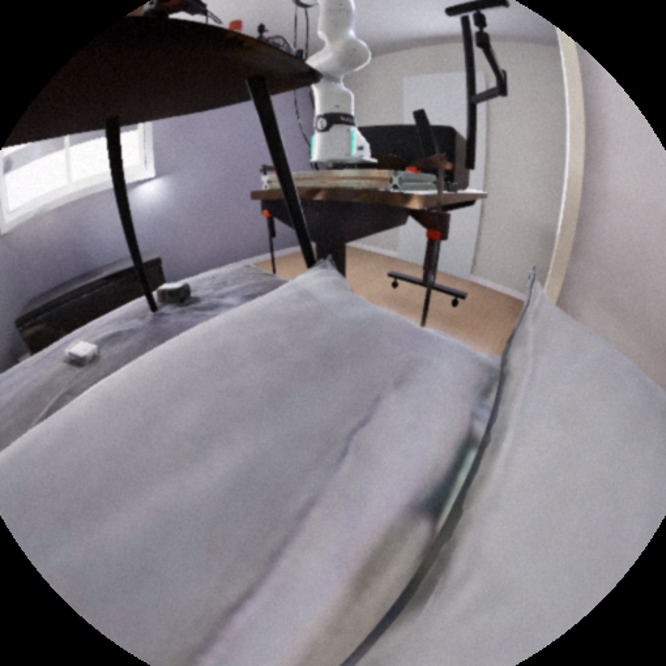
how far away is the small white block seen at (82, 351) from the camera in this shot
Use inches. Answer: 15.2 inches
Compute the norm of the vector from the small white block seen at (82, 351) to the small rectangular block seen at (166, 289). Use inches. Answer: 11.4 inches
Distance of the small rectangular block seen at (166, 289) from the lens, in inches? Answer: 24.0 inches
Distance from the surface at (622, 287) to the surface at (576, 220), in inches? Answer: 15.4 inches
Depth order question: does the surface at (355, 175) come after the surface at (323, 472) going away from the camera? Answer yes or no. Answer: Yes
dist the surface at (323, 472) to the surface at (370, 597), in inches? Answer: 3.0 inches
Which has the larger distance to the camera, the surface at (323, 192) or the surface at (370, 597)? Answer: The surface at (323, 192)
